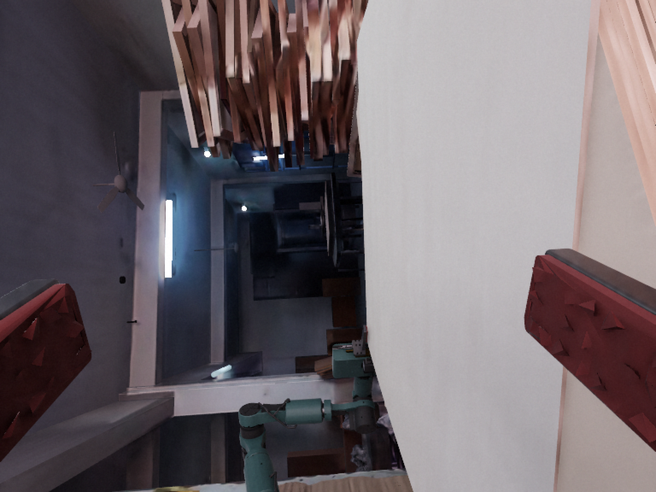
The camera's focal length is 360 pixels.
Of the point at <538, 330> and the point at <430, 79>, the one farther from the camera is the point at <430, 79>.
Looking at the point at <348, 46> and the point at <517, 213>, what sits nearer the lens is the point at <517, 213>.
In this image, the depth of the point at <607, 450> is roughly 136 millimeters.
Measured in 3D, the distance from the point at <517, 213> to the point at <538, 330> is 128 millimeters.
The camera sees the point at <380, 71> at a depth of 479 millimeters.
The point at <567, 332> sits 62 millimeters from the camera.
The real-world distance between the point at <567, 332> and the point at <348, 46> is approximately 1792 millimeters.
